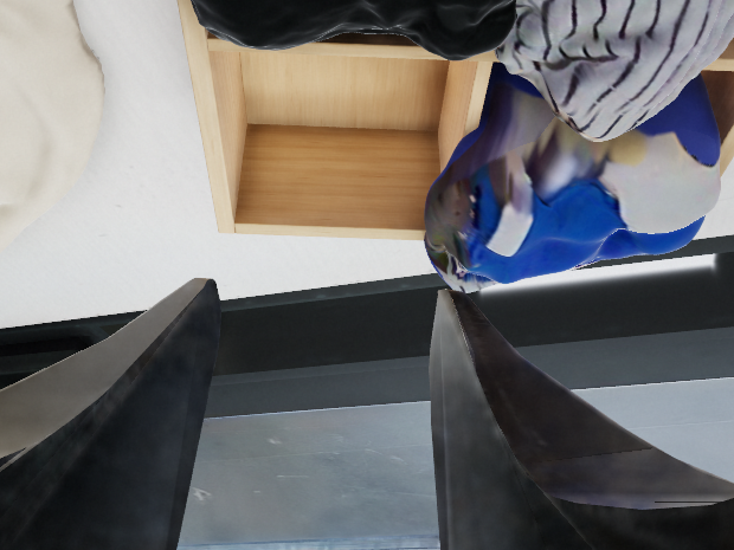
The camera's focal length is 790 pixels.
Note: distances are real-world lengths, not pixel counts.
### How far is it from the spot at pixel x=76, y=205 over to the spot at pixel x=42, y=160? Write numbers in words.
Five centimetres.

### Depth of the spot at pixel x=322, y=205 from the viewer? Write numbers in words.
Twenty-seven centimetres.

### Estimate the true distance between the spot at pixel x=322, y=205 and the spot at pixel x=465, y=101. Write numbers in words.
Seven centimetres.

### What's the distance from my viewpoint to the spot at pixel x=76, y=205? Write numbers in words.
Thirty-five centimetres.

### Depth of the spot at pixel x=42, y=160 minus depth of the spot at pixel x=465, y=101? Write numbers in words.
Six centimetres.

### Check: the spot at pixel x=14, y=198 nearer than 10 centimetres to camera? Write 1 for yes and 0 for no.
0

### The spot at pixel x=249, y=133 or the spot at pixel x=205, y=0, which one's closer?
The spot at pixel x=205, y=0.

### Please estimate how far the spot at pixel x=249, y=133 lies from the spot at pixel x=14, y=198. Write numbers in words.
Ten centimetres.

